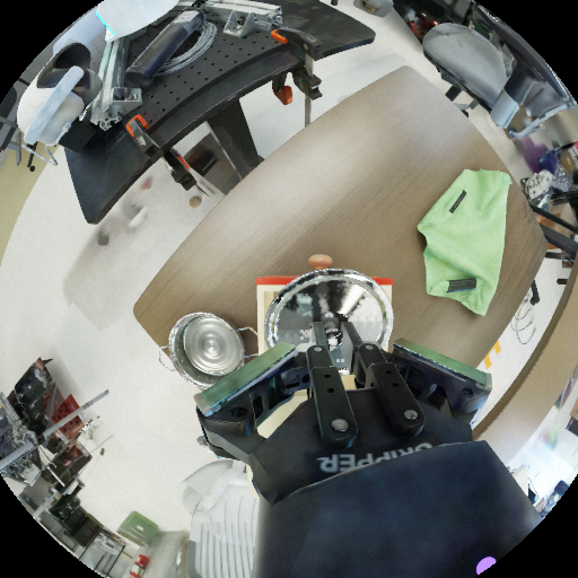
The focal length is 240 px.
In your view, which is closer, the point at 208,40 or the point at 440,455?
the point at 440,455

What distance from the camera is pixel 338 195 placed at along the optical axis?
0.274 meters

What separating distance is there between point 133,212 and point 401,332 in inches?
49.91

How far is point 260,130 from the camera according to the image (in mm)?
947

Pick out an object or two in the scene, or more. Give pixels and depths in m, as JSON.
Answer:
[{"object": "silver pot", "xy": [198, 342], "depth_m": 0.292}, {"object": "enabling switch", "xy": [156, 57], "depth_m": 0.187}, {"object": "grey office chair", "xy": [447, 72], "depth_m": 0.455}, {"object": "green towel", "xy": [454, 252], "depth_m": 0.253}]

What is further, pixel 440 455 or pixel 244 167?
pixel 244 167

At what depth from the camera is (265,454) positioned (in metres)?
0.061

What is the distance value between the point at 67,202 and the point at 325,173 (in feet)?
5.734

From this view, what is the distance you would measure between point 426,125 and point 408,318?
0.296 meters

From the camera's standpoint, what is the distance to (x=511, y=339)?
96.6 cm

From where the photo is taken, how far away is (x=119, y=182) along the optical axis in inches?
10.15

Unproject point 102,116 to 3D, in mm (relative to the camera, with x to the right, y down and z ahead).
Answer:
(-286, -263, 211)

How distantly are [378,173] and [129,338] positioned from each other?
4.272 ft

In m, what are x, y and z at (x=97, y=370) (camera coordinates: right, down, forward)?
(-1.187, 0.508, 1.068)

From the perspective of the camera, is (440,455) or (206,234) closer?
(440,455)

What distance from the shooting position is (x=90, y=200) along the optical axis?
10.27 inches

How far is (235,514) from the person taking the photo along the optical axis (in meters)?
0.412

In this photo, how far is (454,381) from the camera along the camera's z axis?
8.3cm
